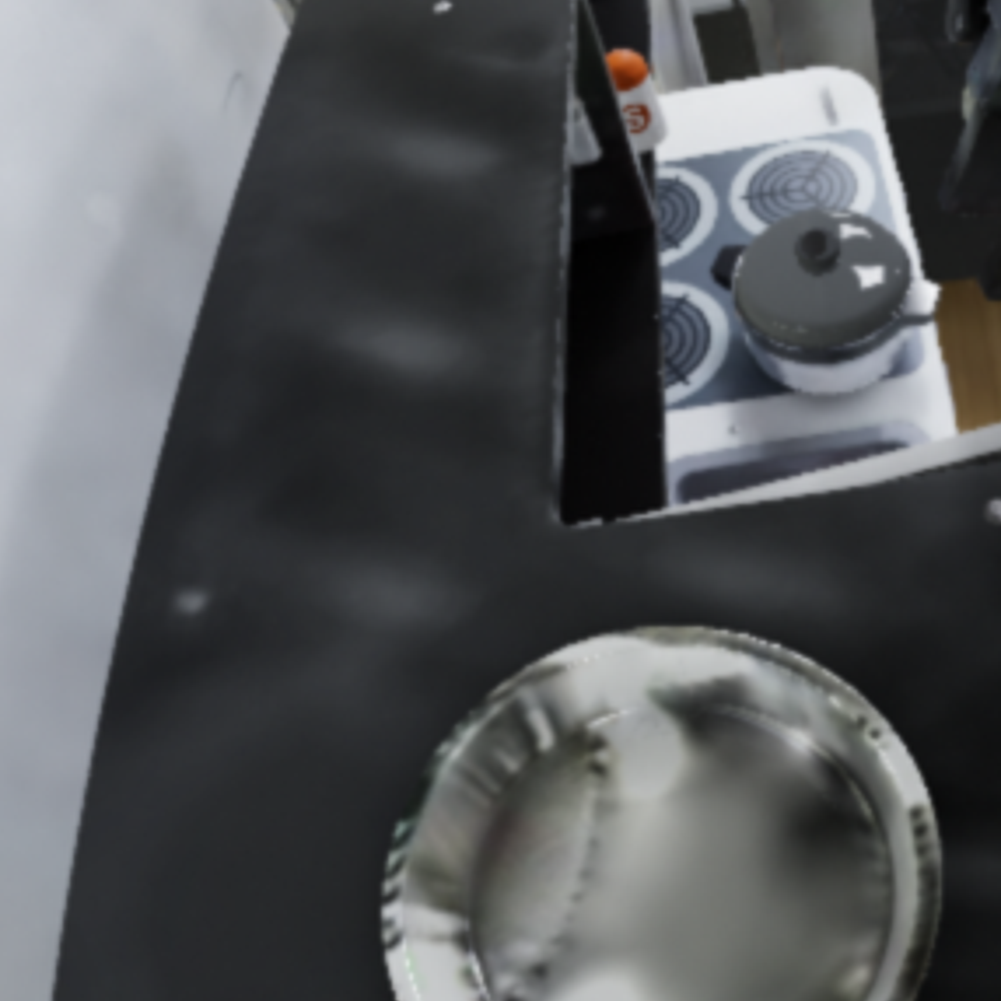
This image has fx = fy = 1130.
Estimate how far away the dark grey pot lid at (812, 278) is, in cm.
74.7
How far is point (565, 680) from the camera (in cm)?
25.9
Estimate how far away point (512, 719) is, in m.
0.26
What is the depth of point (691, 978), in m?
0.23
